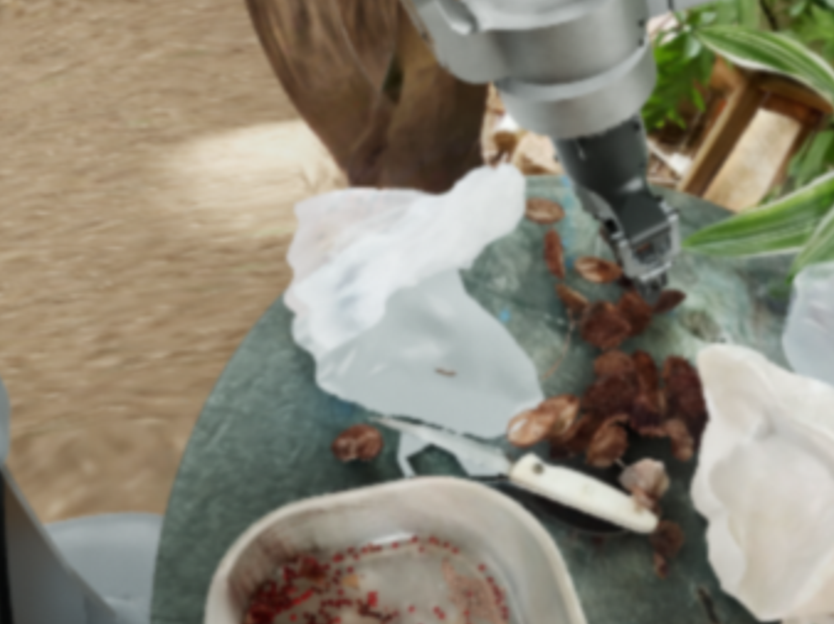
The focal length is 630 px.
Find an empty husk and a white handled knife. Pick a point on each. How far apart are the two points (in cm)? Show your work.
Empty husk: pixel (539, 418), depth ≈ 49.3 cm
White handled knife: pixel (534, 472), depth ≈ 46.3 cm
Difference across the image ≈ 3.9 cm
Depth difference = 49.3 - 46.3 = 3.0 cm
Distance = √(difference across the image² + depth difference²) = √(3.9² + 3.0²) = 4.9 cm
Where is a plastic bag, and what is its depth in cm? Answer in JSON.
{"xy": [393, 245], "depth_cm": 46.4}
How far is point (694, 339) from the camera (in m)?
0.600
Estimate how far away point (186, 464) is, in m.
0.408
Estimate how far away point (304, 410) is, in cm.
45.4
